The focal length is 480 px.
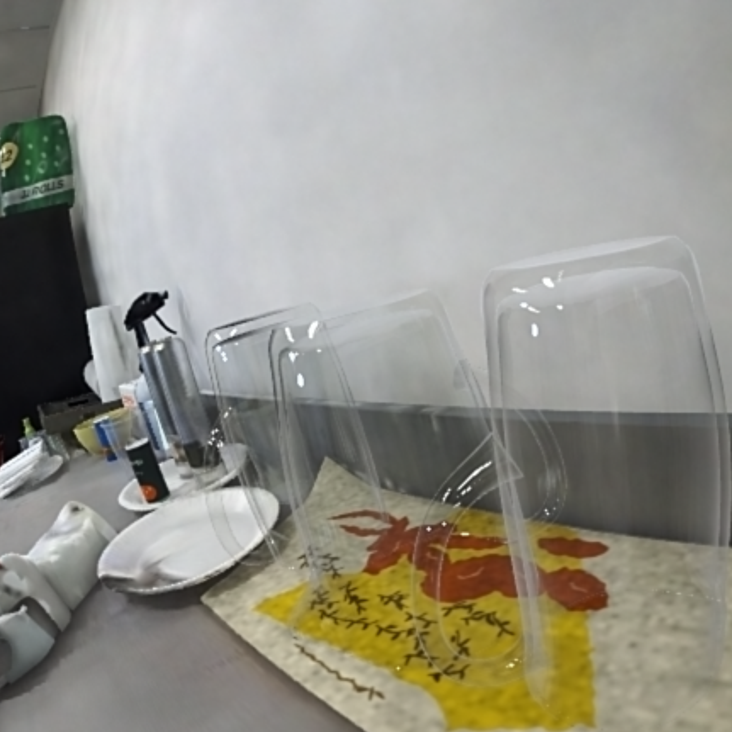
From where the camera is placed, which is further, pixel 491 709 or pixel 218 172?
pixel 218 172

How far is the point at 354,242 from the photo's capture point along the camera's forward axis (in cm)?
46.7

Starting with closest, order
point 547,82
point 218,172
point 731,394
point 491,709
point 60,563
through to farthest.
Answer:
1. point 491,709
2. point 731,394
3. point 547,82
4. point 60,563
5. point 218,172

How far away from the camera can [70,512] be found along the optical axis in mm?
518

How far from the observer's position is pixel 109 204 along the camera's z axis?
1.160 metres

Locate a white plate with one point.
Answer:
(174, 563)

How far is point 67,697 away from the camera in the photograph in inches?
10.59

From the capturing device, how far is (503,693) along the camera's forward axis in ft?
0.703

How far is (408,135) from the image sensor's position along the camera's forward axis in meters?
0.375

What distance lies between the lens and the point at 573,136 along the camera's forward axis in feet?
0.896

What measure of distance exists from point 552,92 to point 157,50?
803mm

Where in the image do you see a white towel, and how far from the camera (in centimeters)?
[14,590], 33.3 centimeters

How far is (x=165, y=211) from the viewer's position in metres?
0.831

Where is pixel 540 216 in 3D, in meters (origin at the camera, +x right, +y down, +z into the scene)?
(0.123, -0.107, 0.313)

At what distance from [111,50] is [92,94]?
260 millimetres

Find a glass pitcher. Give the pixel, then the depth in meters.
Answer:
(615,561), 0.142 meters

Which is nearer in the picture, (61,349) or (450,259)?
(450,259)

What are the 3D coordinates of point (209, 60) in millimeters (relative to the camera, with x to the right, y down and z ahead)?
(-245, -440, 580)

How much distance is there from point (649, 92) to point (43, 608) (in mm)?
662

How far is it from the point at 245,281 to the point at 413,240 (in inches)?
12.95
